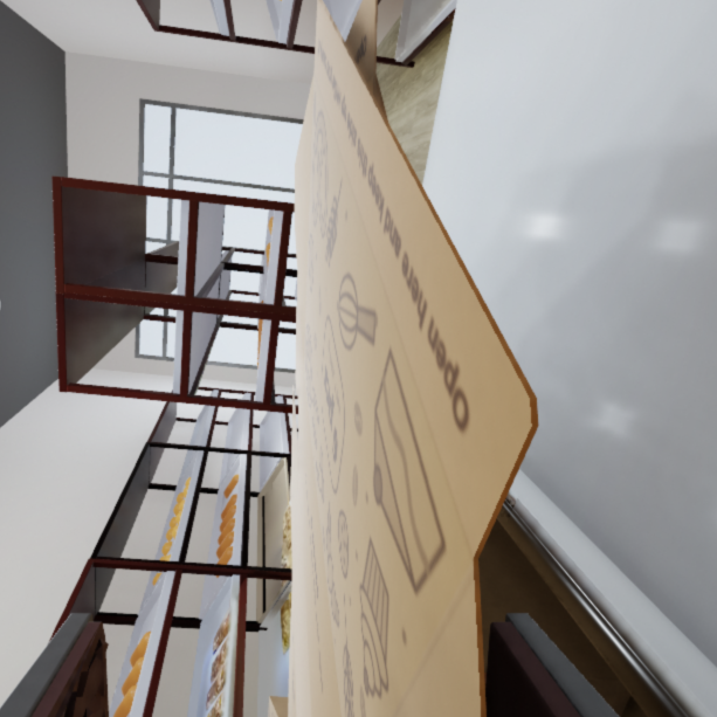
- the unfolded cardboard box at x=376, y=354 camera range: 9 cm
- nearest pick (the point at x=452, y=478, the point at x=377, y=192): The point at x=452, y=478
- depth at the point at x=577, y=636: 19 cm
